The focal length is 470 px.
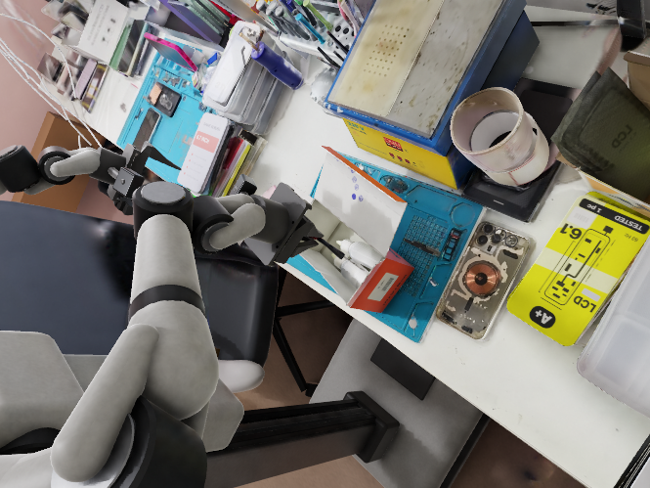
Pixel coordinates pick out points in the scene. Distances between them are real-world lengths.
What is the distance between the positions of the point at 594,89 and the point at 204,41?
92.3 cm

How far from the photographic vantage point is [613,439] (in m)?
0.561

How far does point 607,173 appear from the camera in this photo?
1.831 feet

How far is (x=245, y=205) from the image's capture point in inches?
22.86

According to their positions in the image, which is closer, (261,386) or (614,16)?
(614,16)

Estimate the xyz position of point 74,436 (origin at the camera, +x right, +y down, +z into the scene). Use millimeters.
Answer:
(-150, 115, 276)

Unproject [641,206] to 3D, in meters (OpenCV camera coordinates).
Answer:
(0.348, -0.041, 0.529)

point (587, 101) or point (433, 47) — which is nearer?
point (587, 101)

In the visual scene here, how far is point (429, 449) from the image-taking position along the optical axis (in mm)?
1285

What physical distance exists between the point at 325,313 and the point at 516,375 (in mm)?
1203

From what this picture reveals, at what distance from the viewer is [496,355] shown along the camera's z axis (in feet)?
2.150

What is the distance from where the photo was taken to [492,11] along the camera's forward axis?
0.604 metres

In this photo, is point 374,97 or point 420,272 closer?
point 374,97

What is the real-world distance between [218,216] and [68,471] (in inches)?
12.54

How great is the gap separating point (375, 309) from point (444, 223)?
17.2cm

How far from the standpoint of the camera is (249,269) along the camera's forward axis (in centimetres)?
149.0

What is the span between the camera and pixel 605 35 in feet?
2.147
